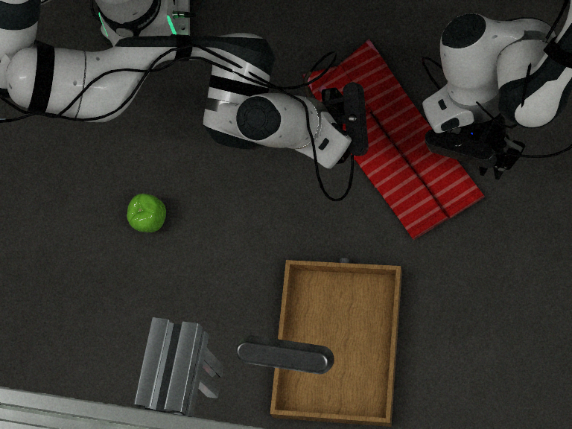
camera-to-pixel column 231, row 157 distance:
2.31m
depth of the box at column 322, row 312:
2.17m
pixel column 45, row 121 observed depth:
2.40m
depth at the green apple at column 144, row 205:
2.22m
d(pixel column 249, row 304, the box at column 322, row 312):
0.14m
pixel column 144, row 340 observed depth:
2.20m
viewer distance to pixel column 538, row 246:
2.16m
depth at pixel column 249, row 304:
2.20m
